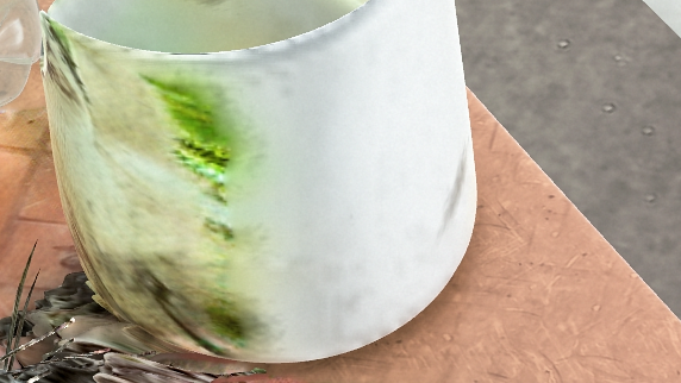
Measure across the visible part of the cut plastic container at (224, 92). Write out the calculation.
Actual size ≈ 20.5 cm
Opposite edges: (56, 175), (468, 115)
Size in pixels = √((468 - 56)² + (175 - 115)²) = 416 px
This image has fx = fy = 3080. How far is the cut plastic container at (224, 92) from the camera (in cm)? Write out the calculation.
Distance = focal length · actual size / size in pixels = 3080 · 20.5 / 416 = 151.8 cm
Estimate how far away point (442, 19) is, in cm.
146.1
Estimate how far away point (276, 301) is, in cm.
150.5
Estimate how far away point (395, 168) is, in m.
1.47
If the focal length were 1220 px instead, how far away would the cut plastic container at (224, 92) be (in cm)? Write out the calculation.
Distance = focal length · actual size / size in pixels = 1220 · 20.5 / 416 = 60.1 cm
